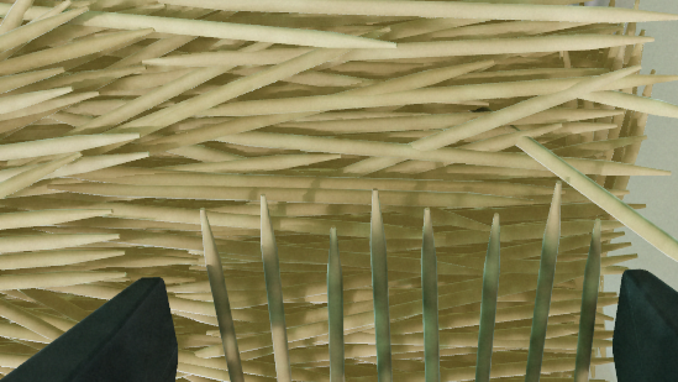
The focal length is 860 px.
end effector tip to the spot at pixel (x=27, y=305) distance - 2 inches
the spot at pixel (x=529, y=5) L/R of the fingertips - Right
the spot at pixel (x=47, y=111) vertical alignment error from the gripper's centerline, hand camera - Up 1 inch
